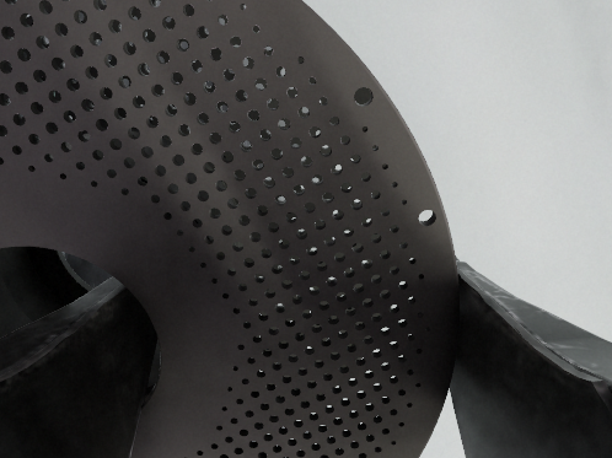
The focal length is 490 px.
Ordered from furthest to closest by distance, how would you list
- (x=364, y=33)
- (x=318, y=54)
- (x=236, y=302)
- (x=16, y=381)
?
(x=364, y=33) > (x=236, y=302) > (x=318, y=54) > (x=16, y=381)

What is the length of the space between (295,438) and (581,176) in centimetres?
18.0

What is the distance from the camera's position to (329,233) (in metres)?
0.110

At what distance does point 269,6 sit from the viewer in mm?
92

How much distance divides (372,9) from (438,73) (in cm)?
3.8

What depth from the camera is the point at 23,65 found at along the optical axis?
0.313ft

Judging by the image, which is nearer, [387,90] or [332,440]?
[332,440]

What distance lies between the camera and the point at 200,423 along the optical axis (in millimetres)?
131

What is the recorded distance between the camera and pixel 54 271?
184mm

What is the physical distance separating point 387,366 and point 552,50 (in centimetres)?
15.8

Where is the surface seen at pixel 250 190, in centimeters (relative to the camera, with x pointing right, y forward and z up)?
(-2.0, 17.3, 1.3)

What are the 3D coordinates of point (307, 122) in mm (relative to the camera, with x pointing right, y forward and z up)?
(0, 100, 22)

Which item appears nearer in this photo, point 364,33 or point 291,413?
point 291,413

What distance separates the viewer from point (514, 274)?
244 mm

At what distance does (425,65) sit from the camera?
200 millimetres

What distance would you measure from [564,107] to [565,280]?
8.8cm

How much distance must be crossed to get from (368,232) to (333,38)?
42 millimetres

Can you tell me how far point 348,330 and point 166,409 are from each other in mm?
52

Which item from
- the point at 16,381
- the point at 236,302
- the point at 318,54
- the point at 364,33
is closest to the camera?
the point at 16,381

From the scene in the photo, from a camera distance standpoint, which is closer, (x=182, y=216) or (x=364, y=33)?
(x=182, y=216)

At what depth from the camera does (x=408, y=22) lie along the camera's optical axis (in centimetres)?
19.3

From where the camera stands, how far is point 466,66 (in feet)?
0.663

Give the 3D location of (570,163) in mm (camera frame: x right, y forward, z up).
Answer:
(121, 225, 30)
